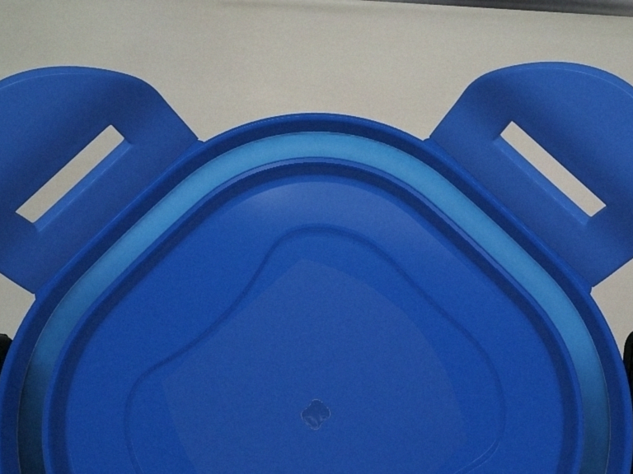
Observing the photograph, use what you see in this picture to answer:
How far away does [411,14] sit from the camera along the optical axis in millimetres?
345

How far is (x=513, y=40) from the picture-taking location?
0.322m

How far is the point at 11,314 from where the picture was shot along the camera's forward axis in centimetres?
31.5

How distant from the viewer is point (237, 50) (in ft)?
1.185

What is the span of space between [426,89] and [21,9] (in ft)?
0.855

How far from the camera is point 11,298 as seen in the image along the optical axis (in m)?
0.319

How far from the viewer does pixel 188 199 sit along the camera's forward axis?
0.334 ft

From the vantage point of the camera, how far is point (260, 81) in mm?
347

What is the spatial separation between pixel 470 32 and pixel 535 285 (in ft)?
0.856

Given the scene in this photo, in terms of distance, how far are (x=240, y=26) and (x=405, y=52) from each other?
0.313 ft

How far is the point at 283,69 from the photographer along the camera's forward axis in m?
0.347

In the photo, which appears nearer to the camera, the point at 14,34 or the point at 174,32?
the point at 174,32

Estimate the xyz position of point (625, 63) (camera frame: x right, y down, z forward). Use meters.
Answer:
(0.141, -0.079, 0.302)

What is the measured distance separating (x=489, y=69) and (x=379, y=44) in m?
0.058

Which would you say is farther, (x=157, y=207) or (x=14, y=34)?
(x=14, y=34)

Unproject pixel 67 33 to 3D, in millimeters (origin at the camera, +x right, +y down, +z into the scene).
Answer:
(-144, -119, 398)

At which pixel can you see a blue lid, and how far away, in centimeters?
[422, 306], 9.9 centimeters

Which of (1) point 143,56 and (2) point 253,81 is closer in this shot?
(2) point 253,81
